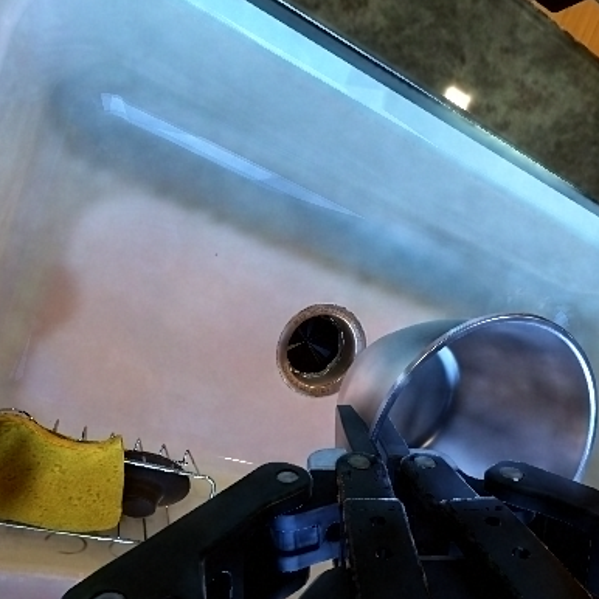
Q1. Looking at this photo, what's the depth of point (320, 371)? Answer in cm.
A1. 64.2 cm

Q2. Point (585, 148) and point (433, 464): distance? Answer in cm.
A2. 36.2 cm

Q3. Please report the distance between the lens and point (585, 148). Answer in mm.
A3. 394 mm

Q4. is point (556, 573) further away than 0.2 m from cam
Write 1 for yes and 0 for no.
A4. 0

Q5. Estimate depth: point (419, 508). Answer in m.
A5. 0.109 m

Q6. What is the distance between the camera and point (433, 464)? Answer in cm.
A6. 11.9 cm

